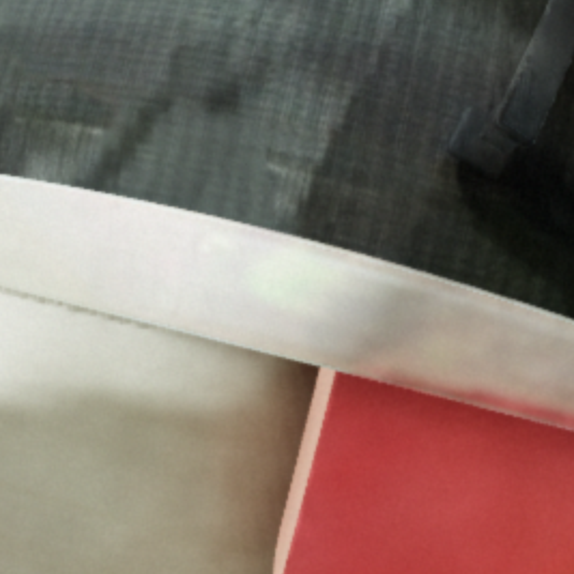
Prompt: Depth to the spot at (198, 125), please. Report lengths in metres. Return JSON.
Response: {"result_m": 0.750}

Prompt: What's the as-the-crow-flies distance from the spot at (48, 291) to the spot at (142, 265), in metres? Return JSON.
Response: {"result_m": 0.013}

Prompt: What's the front-to-back distance from the spot at (142, 265) to the spot at (411, 97), relative to the camera, in metres? Return JSON.
Response: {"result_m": 0.685}

Prompt: Compute the depth difference, the spot at (149, 385) minus the spot at (525, 536). Report lengths in metres. Return JSON.
Response: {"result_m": 0.021}

Prompt: what is distance between the spot at (390, 534) and the spot at (198, 125)
Report lengths in metres. Return JSON.
Response: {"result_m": 0.743}

Prompt: Can you measure the spot at (525, 536) to the spot at (149, 385), in metres? Return JSON.
Response: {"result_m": 0.067}

Prompt: What distance is the spot at (48, 291) from the camera at, in metres? Return JSON.
Response: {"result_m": 0.062}

